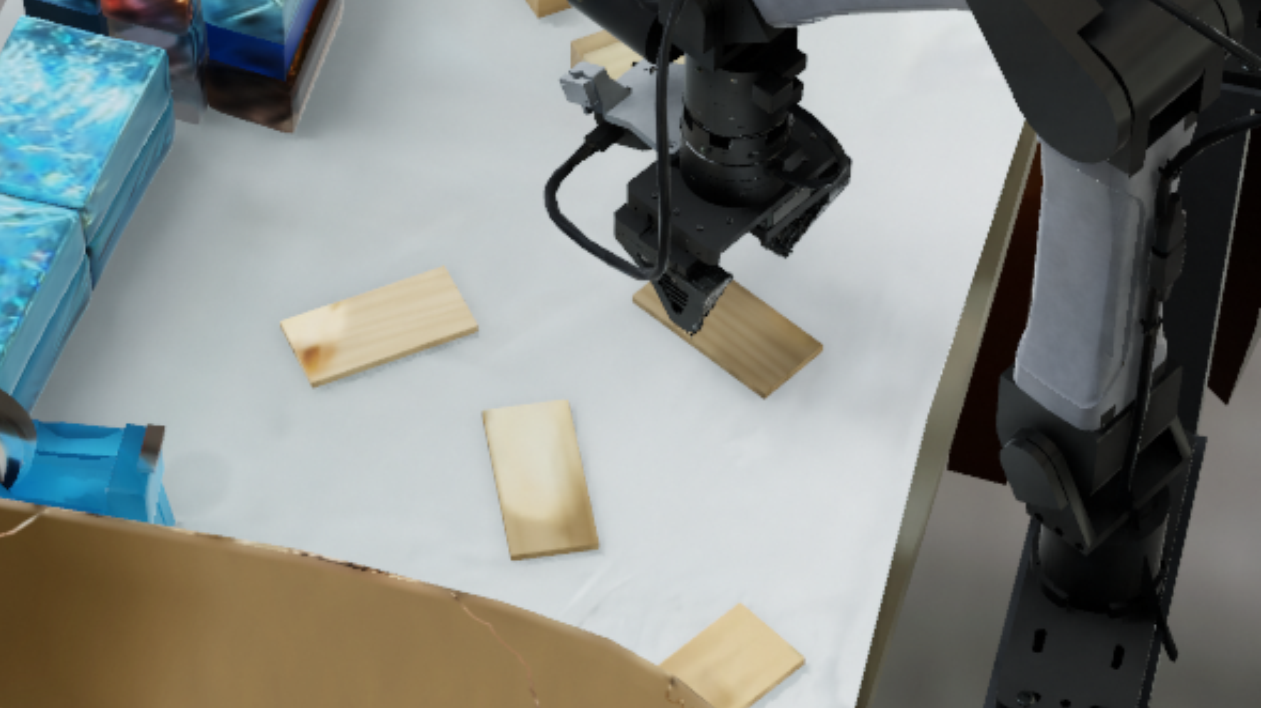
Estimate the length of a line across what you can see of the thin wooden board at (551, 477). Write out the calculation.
Actual size ≈ 4.8 cm
Edge pixels: (495, 488), (583, 471)
Size in the image = √((583 − 495)² + (488 − 471)²) = 90 px
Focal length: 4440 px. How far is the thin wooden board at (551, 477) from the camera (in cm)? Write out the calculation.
Distance = focal length × actual size ÷ size in the image = 4440 × 4.8 ÷ 90 = 236.8 cm
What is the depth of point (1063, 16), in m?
1.979
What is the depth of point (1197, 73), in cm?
201.5
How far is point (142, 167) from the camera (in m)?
2.475
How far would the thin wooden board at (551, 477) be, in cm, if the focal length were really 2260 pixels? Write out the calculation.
Distance = focal length × actual size ÷ size in the image = 2260 × 4.8 ÷ 90 = 120.5 cm
